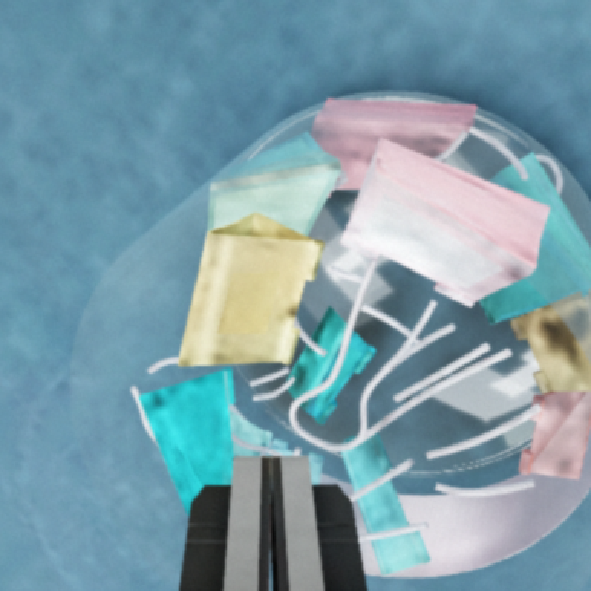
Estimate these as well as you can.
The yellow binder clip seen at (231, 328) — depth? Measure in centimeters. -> 17.6 cm, roughly.
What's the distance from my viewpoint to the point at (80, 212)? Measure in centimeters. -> 23.1 cm, roughly.
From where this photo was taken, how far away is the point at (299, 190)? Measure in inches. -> Depth: 6.6 in.
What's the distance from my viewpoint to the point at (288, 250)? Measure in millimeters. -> Looks like 165 mm.
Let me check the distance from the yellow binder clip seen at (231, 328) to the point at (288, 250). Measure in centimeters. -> Estimated: 2.2 cm.
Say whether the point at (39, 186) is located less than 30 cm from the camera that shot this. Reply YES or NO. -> YES.
